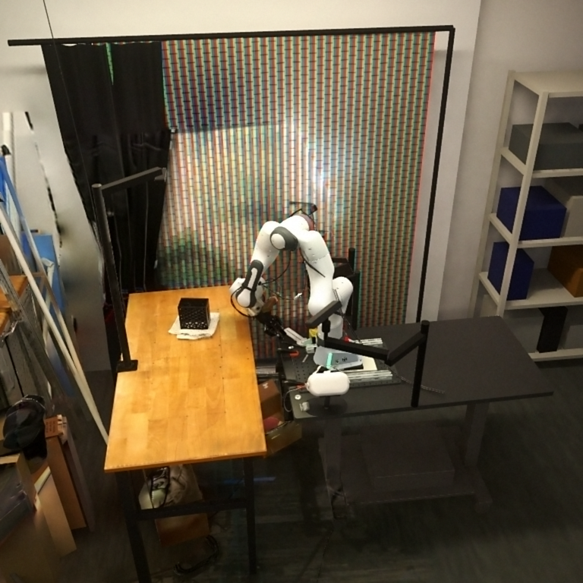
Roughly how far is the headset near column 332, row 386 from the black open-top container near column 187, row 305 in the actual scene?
0.89 meters
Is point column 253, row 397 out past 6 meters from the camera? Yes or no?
No
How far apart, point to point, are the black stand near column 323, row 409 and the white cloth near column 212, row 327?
0.71 meters
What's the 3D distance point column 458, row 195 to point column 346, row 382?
1.77 meters
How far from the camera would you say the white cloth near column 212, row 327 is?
3.04 meters
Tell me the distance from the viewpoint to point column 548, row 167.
3.35 meters
